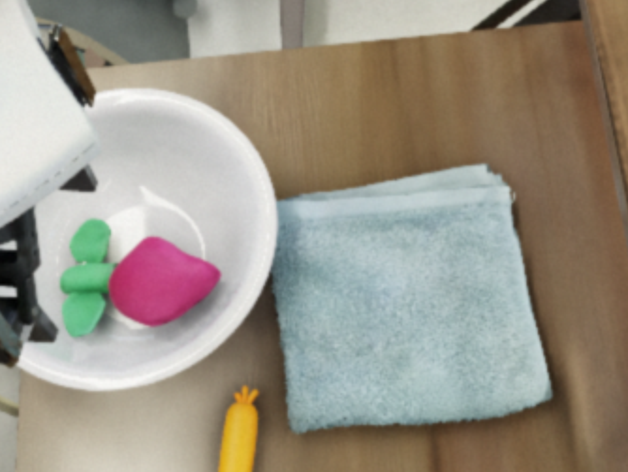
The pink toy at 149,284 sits 0.638 metres from the camera.
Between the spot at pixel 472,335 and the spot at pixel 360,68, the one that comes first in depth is the spot at pixel 472,335.
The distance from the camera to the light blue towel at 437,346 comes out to 0.634 metres.
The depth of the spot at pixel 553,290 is 0.663 metres.
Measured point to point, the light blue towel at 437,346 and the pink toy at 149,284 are 0.195 metres apart.
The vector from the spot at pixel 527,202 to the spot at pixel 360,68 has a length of 0.165 metres.
